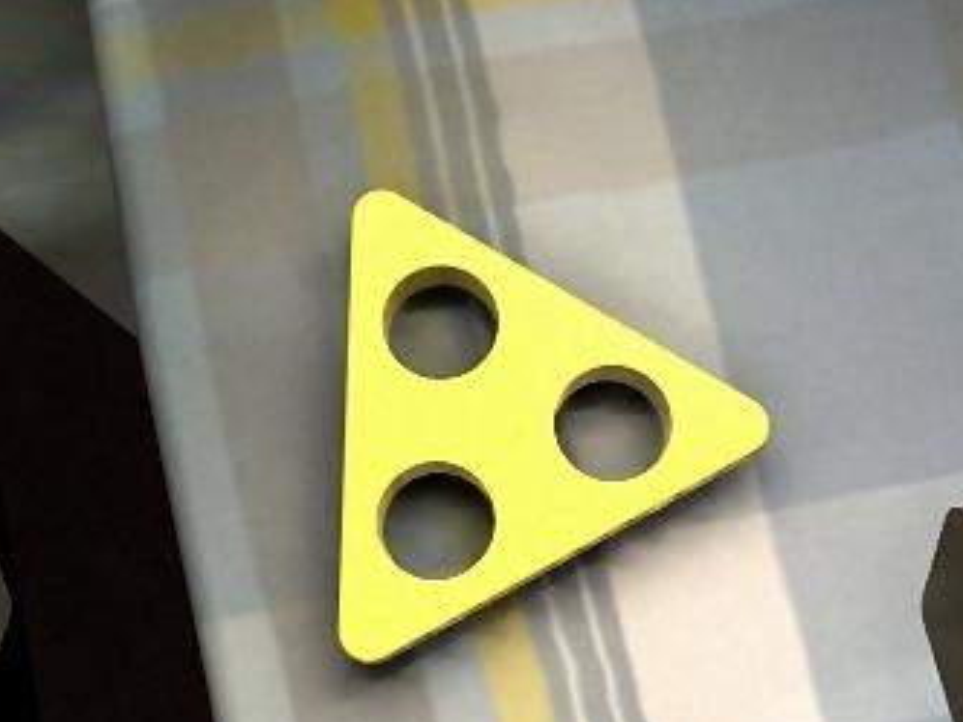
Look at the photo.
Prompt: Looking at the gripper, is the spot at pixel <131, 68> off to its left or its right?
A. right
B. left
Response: B. left

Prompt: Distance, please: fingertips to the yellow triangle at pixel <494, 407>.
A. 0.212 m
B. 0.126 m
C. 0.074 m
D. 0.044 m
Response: D. 0.044 m

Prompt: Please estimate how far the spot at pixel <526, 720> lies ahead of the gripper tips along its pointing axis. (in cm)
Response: 2.0 cm

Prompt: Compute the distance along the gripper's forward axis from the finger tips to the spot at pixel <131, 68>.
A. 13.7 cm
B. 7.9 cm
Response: B. 7.9 cm

